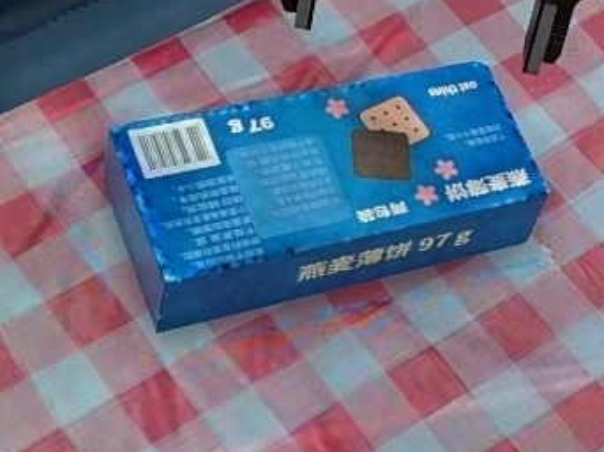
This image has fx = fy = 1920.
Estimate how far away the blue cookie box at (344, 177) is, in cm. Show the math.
Actual span ≈ 21.5 cm
Edge pixels: (122, 233), (522, 134)
Span in the image = √((522 - 122)² + (233 - 134)²) = 412 px
Depth = focal length × actual span / span in the image = 1920 × 21.5 / 412 = 100.2 cm
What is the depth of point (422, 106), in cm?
101.2
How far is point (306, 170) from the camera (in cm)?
97.1
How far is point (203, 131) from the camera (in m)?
0.97
